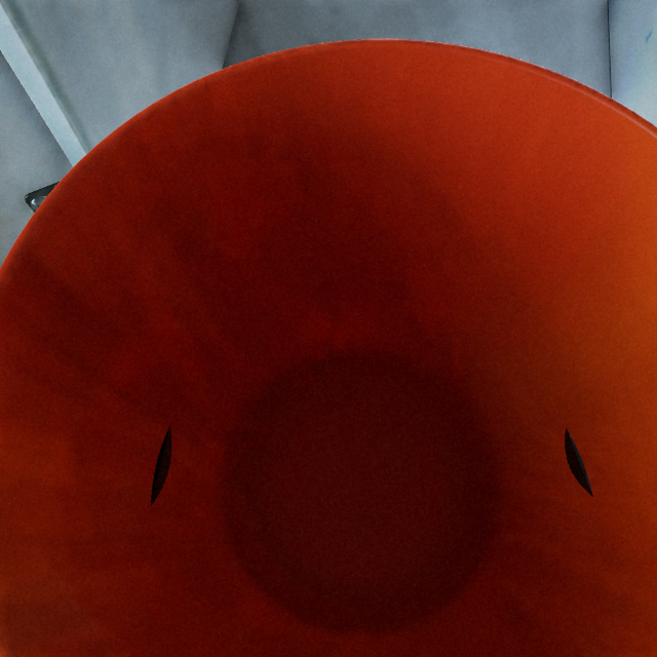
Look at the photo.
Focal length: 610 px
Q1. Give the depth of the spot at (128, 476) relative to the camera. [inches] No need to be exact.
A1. Close to 3 inches.

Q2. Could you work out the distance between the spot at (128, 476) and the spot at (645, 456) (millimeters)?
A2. About 67 millimeters.

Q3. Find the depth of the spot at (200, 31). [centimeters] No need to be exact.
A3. Its depth is about 32 centimeters.

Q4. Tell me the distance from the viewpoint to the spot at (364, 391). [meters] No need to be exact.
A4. Around 0.14 meters.

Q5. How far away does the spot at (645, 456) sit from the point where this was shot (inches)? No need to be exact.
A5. 3 inches from the camera.

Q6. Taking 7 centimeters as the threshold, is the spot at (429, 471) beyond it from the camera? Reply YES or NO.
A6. YES

